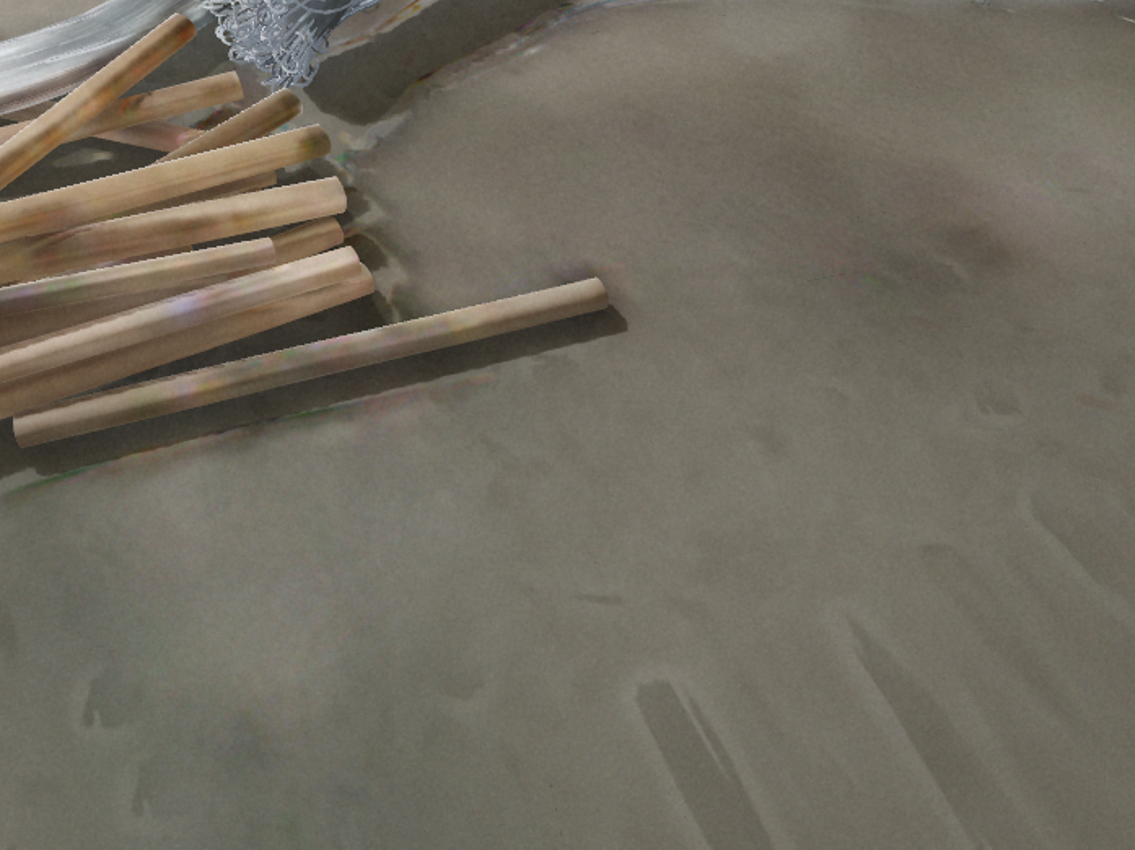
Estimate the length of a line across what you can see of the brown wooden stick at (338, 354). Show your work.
Actual size ≈ 23.3 cm
Edges: (15, 430), (607, 292)
Size in pixels = √((607 - 15)² + (430 - 292)²) = 608 px
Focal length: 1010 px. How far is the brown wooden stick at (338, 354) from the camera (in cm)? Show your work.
Distance = focal length · actual size / size in pixels = 1010 · 23.3 / 608 = 38.7 cm
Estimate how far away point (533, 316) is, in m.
0.409
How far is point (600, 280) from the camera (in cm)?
42.0
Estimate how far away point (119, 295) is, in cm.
38.8
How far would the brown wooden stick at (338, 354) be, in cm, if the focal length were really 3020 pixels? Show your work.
Distance = focal length · actual size / size in pixels = 3020 · 23.3 / 608 = 115.7 cm
